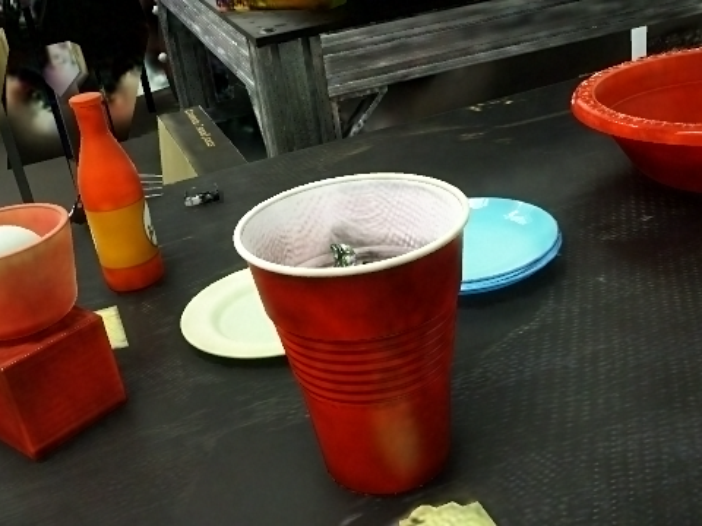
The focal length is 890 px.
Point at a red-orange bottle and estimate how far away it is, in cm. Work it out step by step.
Pixel: (123, 205)
Edges: (95, 137), (139, 290)
Size in the image = √((139 - 95)² + (290 - 137)²) = 159 px
Physical size ≈ 8.7 cm
Distance from the camera = focal length · physical size / size in the image = 890 · 8.7 / 159 = 48.7 cm
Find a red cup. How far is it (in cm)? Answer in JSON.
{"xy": [407, 281], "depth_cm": 26.8}
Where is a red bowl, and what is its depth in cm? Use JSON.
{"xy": [693, 97], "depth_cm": 58.3}
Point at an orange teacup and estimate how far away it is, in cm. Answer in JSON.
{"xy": [2, 284], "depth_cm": 34.4}
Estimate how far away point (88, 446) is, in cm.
37.1
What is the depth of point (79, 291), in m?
0.51
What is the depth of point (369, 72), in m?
0.73
